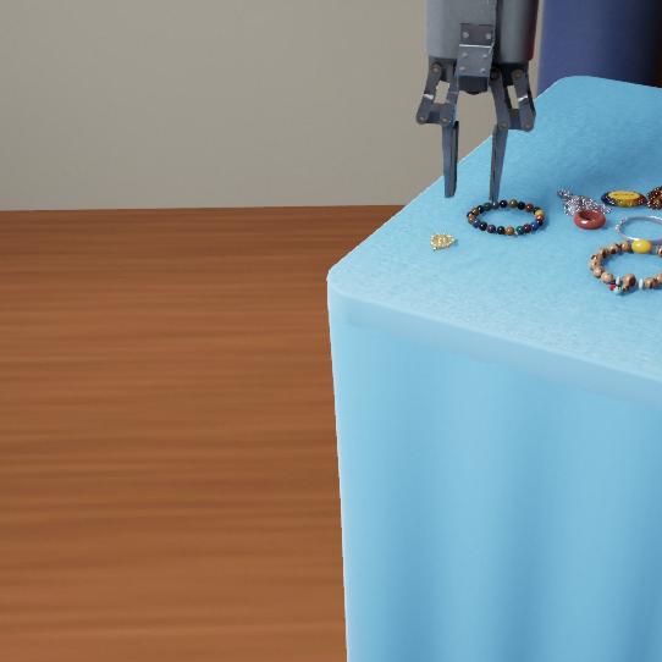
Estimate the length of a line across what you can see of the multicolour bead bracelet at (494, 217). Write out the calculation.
Physical size ≈ 6.9 cm
Edge pixels: (466, 217), (544, 217)
Apparent size = 544 - 466 = 78 px
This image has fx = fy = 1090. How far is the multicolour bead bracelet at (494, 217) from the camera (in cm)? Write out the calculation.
Distance = focal length · physical size / apparent size = 1090 · 6.9 / 78 = 96.4 cm
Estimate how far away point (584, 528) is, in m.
0.86
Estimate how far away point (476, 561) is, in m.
0.94
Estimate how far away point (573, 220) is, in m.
0.96
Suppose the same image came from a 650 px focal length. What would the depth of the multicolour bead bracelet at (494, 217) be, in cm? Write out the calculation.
Distance = focal length · physical size / apparent size = 650 · 6.9 / 78 = 57.5 cm
